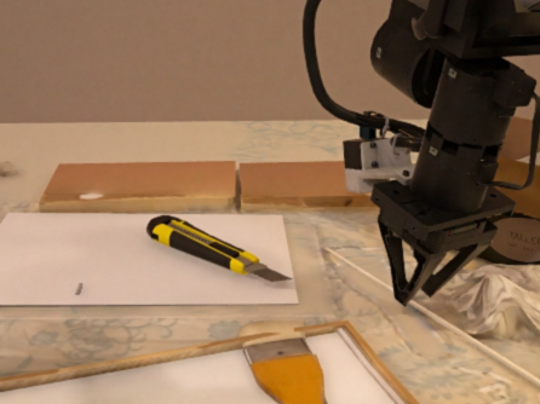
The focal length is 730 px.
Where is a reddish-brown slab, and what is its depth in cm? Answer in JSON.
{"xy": [166, 178], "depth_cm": 86.4}
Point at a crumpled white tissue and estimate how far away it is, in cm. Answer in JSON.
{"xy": [489, 304], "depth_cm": 59.1}
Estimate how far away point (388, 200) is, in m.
0.55
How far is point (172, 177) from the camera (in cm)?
86.9
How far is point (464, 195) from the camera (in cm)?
53.5
